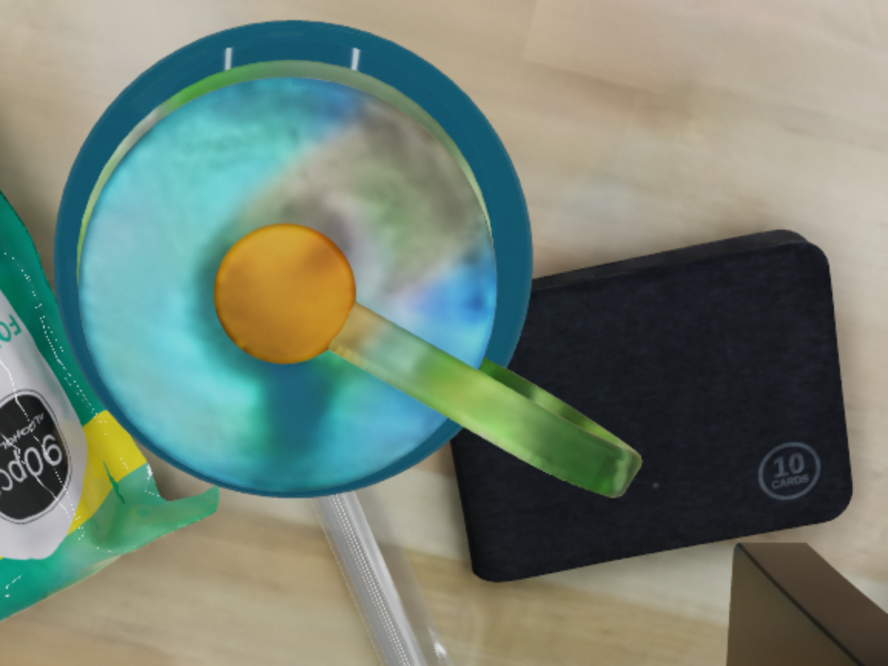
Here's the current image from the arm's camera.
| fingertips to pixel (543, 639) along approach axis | 11 inches |
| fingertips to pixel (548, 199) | 11 inches |
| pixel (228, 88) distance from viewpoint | 9 inches |
